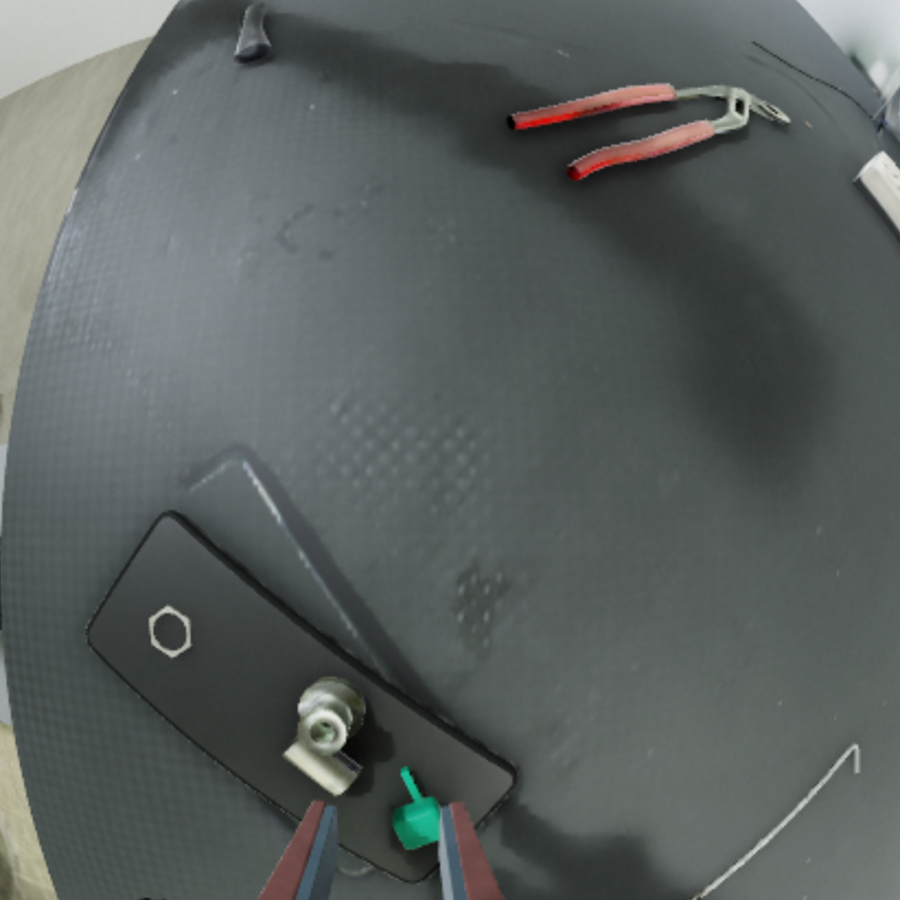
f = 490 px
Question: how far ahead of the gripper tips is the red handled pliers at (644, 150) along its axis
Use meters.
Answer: 0.040 meters in the pointing direction.

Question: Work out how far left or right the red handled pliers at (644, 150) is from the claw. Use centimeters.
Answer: Should be 13.8 centimeters to the right.

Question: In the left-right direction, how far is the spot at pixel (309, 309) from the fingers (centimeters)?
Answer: 3.6 centimeters to the left.

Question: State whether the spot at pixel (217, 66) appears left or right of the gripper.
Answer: It's left for the spot at pixel (217, 66).

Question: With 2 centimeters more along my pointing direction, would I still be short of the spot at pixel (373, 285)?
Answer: Yes.

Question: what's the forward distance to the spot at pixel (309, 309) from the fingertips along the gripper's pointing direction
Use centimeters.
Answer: Something like 5.0 centimeters.

